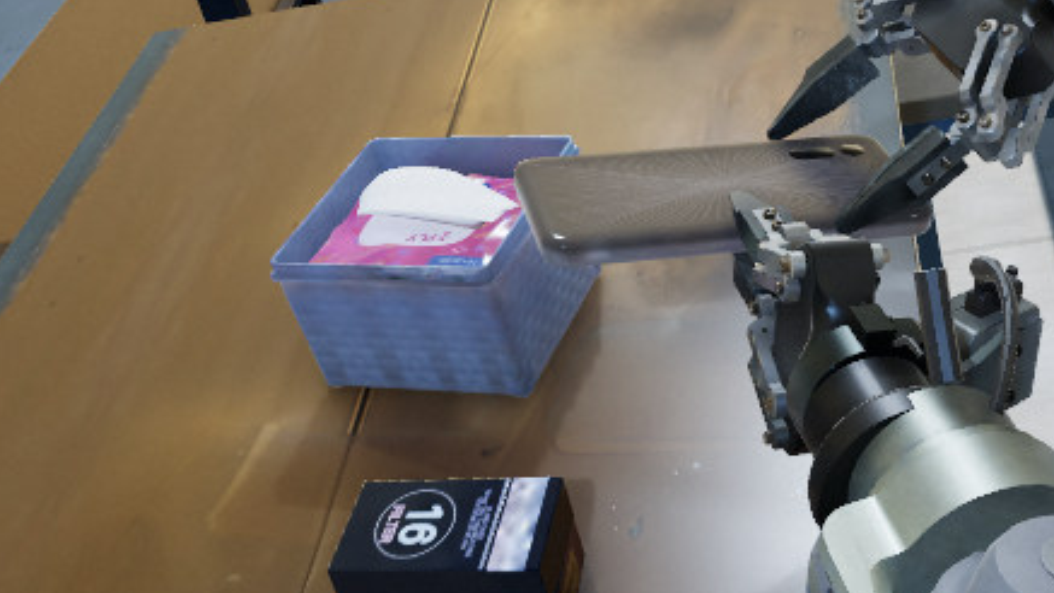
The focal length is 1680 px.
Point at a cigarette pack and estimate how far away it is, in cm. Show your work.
Position in the image: (377, 567)
Opposite edges: (337, 543), (566, 543)
Apparent size = 566 - 337 = 229 px
True size ~ 10.0 cm
Depth = focal length * true size / apparent size = 1680 * 10.0 / 229 = 73.4 cm
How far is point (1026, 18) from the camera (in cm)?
71.6
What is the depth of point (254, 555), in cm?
81.5
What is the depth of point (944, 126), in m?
1.690
